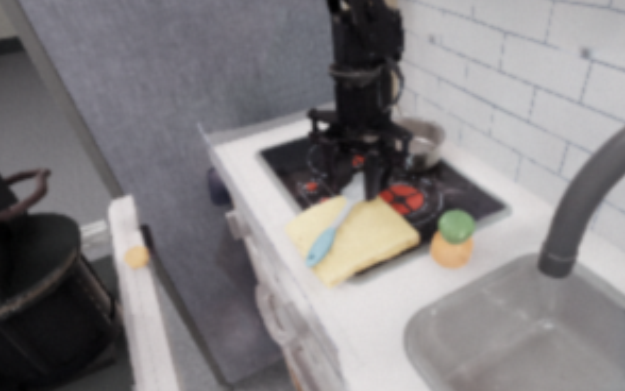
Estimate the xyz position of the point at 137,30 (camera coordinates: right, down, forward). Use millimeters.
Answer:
(-209, -198, 584)

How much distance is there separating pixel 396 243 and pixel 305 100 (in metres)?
0.406

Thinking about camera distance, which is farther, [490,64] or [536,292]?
[490,64]

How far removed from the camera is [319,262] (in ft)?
1.246

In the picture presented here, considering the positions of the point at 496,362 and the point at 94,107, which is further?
the point at 94,107

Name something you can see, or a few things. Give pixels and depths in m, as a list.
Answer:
- oven door (262, 294): 0.570 m
- yellow cloth (373, 226): 0.399 m
- orange toy (455, 256): 0.349 m

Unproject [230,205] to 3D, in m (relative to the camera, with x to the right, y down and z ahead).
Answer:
(-0.135, 0.022, 0.757)

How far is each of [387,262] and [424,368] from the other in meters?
0.113

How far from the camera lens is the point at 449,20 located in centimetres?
47.8

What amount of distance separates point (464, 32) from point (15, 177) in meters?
0.434

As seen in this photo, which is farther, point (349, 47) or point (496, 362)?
point (496, 362)

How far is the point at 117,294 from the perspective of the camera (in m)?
0.391

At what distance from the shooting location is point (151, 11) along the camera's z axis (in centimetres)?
58.0

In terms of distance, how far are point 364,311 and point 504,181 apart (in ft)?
0.784

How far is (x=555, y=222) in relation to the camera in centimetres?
23.2

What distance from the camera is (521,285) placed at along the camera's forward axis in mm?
351

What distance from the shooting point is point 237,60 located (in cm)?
64.7

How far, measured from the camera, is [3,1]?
523mm
